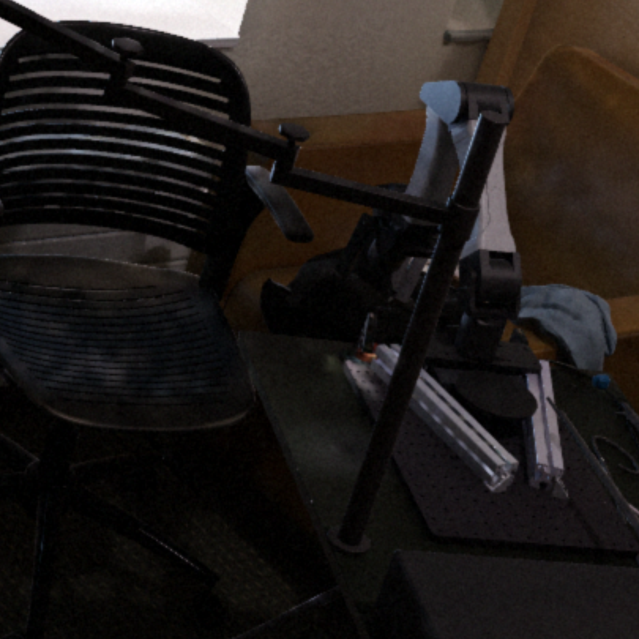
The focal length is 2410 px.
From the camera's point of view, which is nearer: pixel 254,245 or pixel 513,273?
Pixel 513,273 is the nearer one.

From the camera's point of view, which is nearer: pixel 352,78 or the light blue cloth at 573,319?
The light blue cloth at 573,319 is the nearer one.

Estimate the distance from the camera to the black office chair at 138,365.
That's 12.7 feet.

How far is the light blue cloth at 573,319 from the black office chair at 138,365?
Around 2.3 feet, point to point.

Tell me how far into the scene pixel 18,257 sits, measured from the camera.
Roughly 13.2 feet from the viewpoint.

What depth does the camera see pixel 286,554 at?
14.2 feet.

